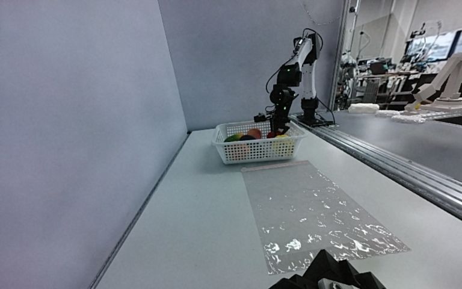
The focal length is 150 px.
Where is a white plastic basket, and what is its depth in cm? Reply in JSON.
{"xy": [221, 130], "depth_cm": 74.4}
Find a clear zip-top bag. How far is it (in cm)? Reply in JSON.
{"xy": [317, 217], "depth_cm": 33.4}
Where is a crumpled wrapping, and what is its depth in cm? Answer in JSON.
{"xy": [397, 118], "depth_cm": 78.3}
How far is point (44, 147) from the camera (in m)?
0.235
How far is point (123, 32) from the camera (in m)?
0.472
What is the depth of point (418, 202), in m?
0.344
